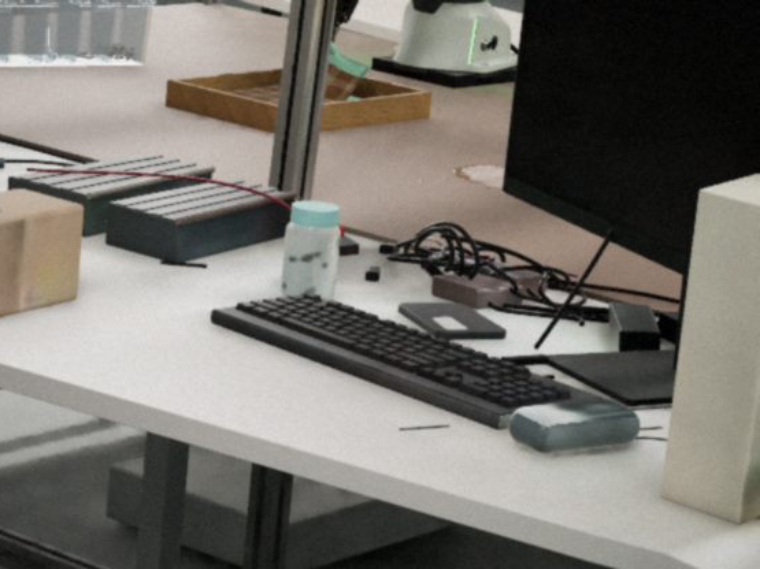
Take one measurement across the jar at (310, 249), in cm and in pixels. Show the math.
Physical span ≈ 5.9 cm
Edge pixels: (284, 247), (339, 252)
Apparent span = √((339 − 284)² + (252 − 247)²) = 55 px
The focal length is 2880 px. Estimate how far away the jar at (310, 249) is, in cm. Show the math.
Depth = focal length × physical span / apparent span = 2880 × 5.9 / 55 = 308.9 cm
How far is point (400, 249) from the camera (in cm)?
341.0
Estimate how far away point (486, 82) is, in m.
4.579
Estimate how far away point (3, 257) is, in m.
2.910
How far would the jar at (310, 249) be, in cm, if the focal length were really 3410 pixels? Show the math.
Depth = focal length × physical span / apparent span = 3410 × 5.9 / 55 = 365.8 cm
